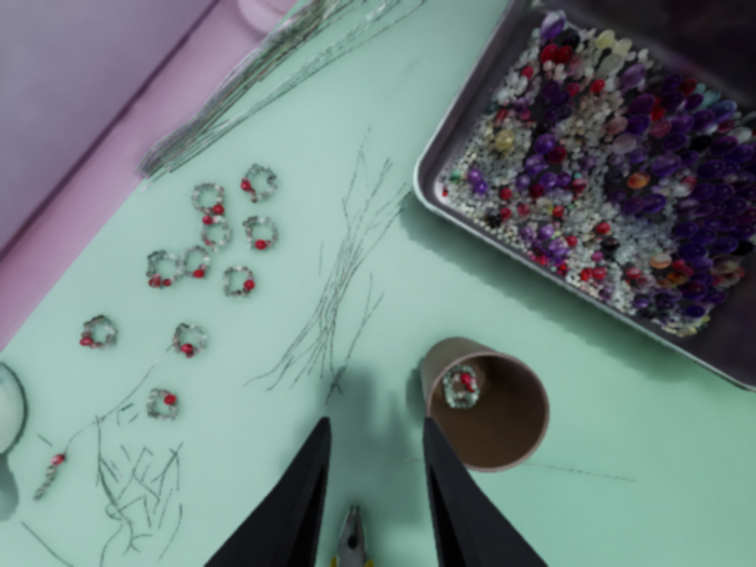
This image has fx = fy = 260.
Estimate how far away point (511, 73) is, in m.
0.194
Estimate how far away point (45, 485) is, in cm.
21.3
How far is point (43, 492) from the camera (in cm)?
21.5
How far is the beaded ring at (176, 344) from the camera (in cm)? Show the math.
Physical size ~ 2.4 cm
Opposite edges: (186, 355), (193, 325)
Size in the image = sqrt((193 - 186)**2 + (355 - 325)**2) = 31 px
Distance = focal length * physical size / size in the image = 260 * 2.4 / 31 = 20.1 cm
